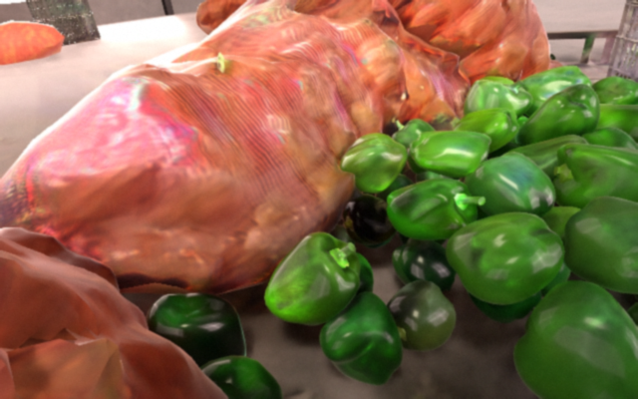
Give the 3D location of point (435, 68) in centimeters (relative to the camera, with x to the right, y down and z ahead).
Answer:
(22.1, -25.0, 72.3)

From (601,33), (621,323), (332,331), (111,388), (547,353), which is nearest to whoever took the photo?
(111,388)

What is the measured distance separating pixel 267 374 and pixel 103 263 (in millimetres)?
204

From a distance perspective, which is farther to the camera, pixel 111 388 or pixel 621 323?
pixel 621 323

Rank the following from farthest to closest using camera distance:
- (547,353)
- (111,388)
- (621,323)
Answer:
(547,353) → (621,323) → (111,388)

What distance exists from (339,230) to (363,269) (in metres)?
0.087

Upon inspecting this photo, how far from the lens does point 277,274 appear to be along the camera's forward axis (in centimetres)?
40.8

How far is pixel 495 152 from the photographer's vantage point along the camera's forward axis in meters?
0.564

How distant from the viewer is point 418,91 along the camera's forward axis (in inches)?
26.28

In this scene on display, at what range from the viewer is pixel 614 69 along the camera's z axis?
3.305 ft

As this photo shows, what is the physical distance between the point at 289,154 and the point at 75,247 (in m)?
0.259

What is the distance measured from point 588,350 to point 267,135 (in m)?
0.373

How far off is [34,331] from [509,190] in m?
0.409

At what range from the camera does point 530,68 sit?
80.7 cm

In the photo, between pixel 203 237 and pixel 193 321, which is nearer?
pixel 193 321

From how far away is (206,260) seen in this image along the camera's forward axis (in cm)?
41.1

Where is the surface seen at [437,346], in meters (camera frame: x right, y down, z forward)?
(0.129, 0.160, 0.413)

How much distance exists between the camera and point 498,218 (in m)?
0.360

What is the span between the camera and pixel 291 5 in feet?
2.084

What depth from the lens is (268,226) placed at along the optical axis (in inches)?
16.93

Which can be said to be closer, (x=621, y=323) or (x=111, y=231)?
(x=621, y=323)

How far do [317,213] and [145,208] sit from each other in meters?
0.195

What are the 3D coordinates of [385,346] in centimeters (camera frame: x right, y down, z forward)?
(6.4, 14.2, 36.6)
